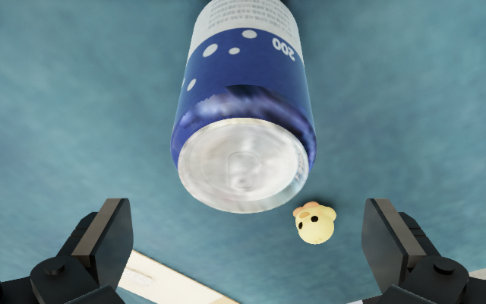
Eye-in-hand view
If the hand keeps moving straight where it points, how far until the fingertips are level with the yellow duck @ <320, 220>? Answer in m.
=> 0.166 m ahead.
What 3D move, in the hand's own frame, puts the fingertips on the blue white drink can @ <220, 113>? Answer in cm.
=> It's 1.0 cm left, 3.5 cm up and 1.5 cm forward.
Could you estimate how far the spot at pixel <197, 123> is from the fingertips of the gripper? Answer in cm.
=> Roughly 4.0 cm.
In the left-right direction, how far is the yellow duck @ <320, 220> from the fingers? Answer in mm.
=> About 63 mm right, I think.
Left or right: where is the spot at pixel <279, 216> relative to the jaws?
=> Confirmed: right.
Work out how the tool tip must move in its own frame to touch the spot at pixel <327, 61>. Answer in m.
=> The TCP reaches the spot at pixel <327, 61> after a tool-frame translation of 0.053 m right, 0.034 m up and 0.136 m forward.
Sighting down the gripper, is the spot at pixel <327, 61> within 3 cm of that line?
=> No
